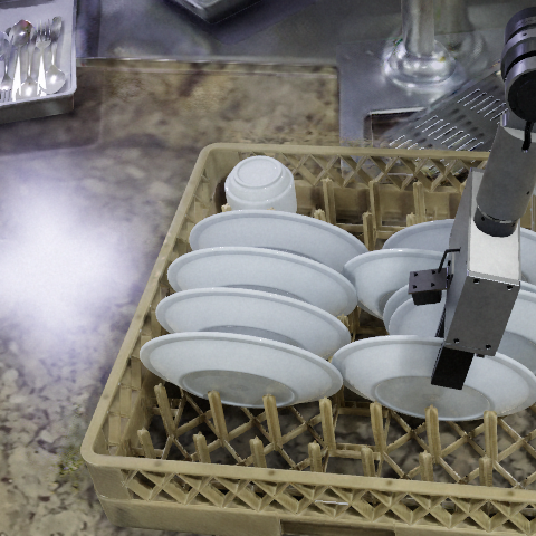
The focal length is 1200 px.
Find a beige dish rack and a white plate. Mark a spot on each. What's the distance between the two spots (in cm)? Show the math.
Beige dish rack: at (150, 510), depth: about 118.5 cm
White plate: at (221, 355), depth: about 112.8 cm
Gap in the image plane: about 17.5 cm
Depth gap = 118.5 - 112.8 = 5.7 cm
Straight-line distance = sqrt(gap in the image plane^2 + depth gap^2) = sqrt(17.5^2 + 5.7^2) = 18.4 cm
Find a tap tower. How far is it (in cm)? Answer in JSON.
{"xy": [438, 65], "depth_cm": 166.0}
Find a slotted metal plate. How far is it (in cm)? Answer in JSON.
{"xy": [480, 126], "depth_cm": 157.5}
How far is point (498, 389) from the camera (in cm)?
112.2
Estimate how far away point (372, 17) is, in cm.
183.1
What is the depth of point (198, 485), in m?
1.144
